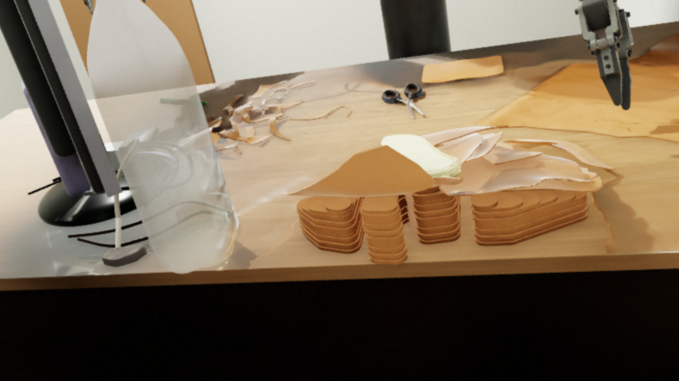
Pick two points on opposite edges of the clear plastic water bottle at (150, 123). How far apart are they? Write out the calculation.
Physical size ≈ 9.5 cm
Endpoints: (110, 137), (202, 106)
Apparent size = √((202 - 110)² + (137 - 106)²) = 97 px
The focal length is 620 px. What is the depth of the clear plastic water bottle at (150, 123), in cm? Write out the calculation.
Depth = focal length · physical size / apparent size = 620 · 9.5 / 97 = 60.7 cm
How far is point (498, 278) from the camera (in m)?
0.638
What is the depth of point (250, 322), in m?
0.744
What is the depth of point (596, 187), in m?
0.587
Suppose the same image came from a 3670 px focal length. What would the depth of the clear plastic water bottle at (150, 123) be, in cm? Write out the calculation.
Depth = focal length · physical size / apparent size = 3670 · 9.5 / 97 = 359.4 cm
